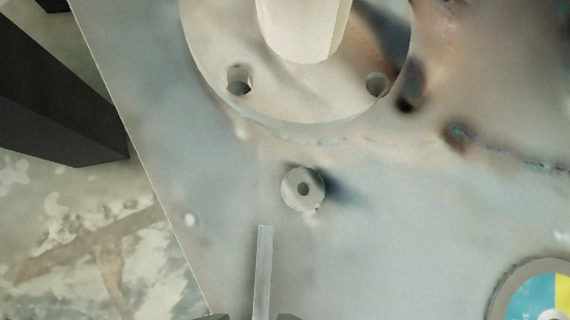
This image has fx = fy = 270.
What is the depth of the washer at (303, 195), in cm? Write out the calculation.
Real size ≈ 1.9 cm
Endpoints: (303, 166), (303, 212)
Apparent size = 212 − 166 = 46 px
Distance = focal length × real size / apparent size = 270 × 1.9 / 46 = 11.2 cm
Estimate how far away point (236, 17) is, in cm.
10.6
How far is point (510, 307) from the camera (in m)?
0.12
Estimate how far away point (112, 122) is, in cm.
70.7
